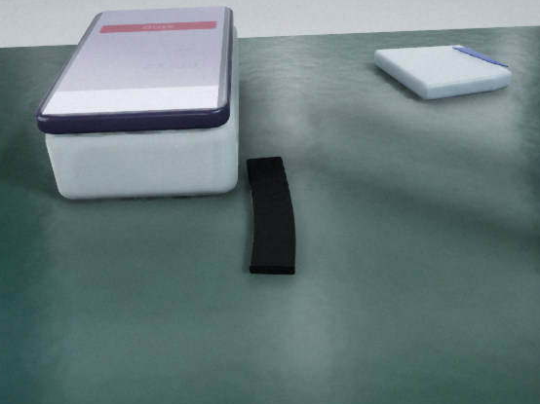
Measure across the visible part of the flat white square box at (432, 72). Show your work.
Physical span ≈ 6.0 cm
Edge pixels: (391, 75), (504, 69)
Span in the image = √((504 − 391)² + (75 − 69)²) = 113 px
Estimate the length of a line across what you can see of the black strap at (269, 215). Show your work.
Physical span ≈ 1.6 cm
Edge pixels: (253, 216), (294, 215)
Span in the image = √((294 − 253)² + (216 − 215)²) = 41 px
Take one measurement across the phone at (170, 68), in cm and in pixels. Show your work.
Physical span ≈ 7.5 cm
Edge pixels: (59, 73), (231, 66)
Span in the image = √((231 − 59)² + (73 − 66)²) = 172 px
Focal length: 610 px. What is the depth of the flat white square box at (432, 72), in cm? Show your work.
Depth = focal length × physical span / span in the image = 610 × 6.0 / 113 = 32.4 cm
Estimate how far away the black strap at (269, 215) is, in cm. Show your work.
Depth = focal length × physical span / span in the image = 610 × 1.6 / 41 = 23.8 cm
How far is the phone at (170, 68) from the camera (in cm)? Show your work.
Depth = focal length × physical span / span in the image = 610 × 7.5 / 172 = 26.6 cm
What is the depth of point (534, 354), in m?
0.181
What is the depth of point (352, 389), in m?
0.173
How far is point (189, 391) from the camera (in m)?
0.175
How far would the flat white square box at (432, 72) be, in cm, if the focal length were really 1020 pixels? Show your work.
Depth = focal length × physical span / span in the image = 1020 × 6.0 / 113 = 54.2 cm
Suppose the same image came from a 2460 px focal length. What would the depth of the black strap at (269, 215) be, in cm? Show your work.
Depth = focal length × physical span / span in the image = 2460 × 1.6 / 41 = 96.0 cm
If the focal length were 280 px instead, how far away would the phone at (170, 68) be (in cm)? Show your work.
Depth = focal length × physical span / span in the image = 280 × 7.5 / 172 = 12.2 cm
